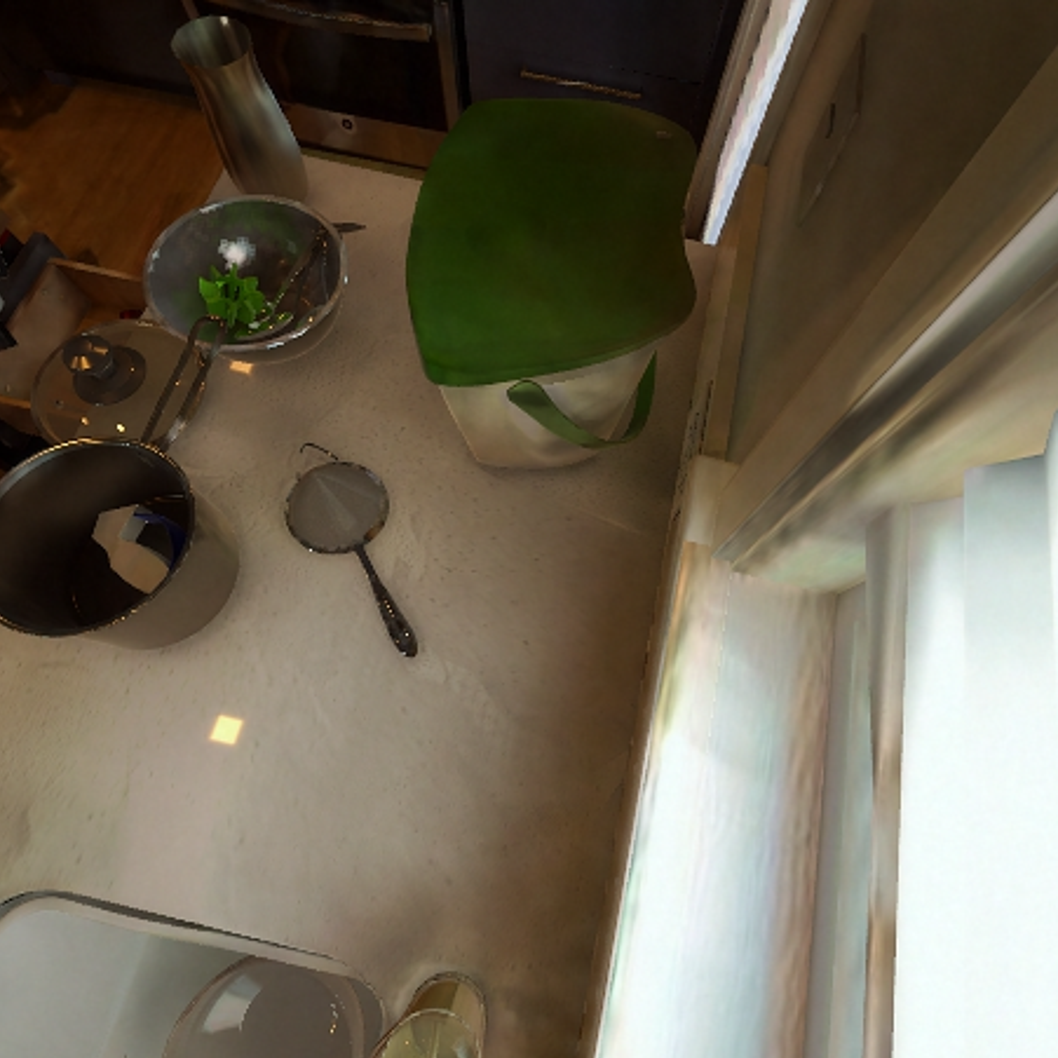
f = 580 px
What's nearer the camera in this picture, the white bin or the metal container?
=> white bin
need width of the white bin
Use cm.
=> 20.4
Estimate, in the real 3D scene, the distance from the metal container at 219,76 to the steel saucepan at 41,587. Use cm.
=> 51.2
